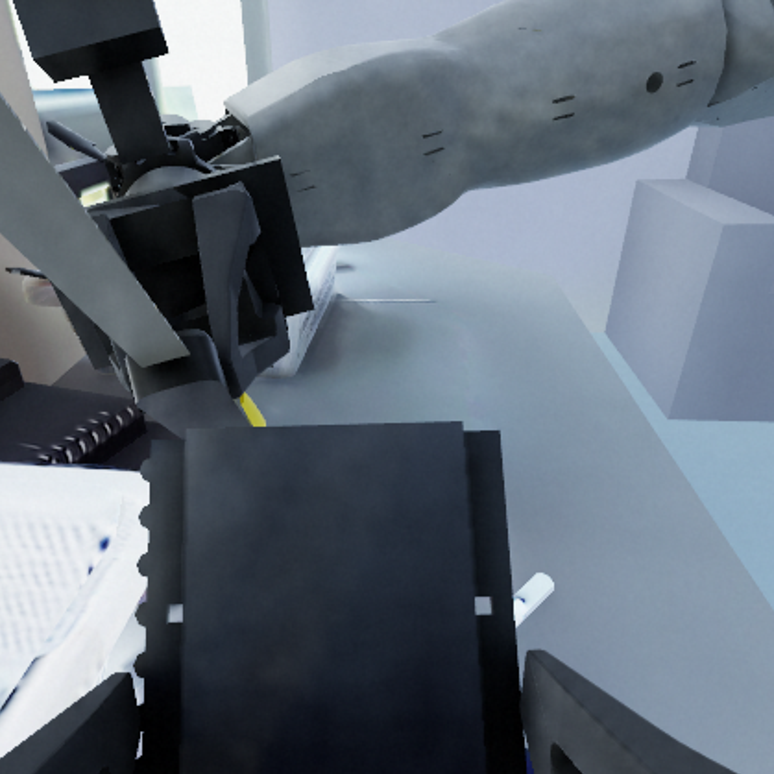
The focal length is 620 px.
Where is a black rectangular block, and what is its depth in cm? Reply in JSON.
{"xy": [351, 741], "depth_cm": 10.2}
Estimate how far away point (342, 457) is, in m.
0.111
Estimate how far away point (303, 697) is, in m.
0.103
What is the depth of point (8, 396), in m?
0.468
